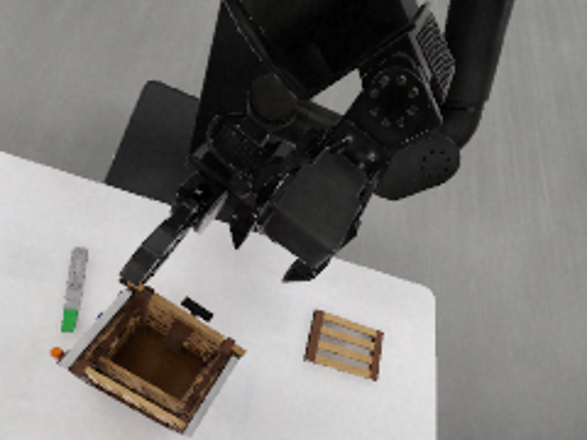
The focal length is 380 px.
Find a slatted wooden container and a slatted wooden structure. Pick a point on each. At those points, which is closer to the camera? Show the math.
Slatted wooden container: pixel (165, 350), depth ≈ 58.9 cm
Slatted wooden structure: pixel (316, 326), depth ≈ 76.6 cm
Depths: 58.9 < 76.6
Answer: slatted wooden container
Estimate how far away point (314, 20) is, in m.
0.239
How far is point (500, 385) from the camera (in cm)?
197.4
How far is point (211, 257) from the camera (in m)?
0.728
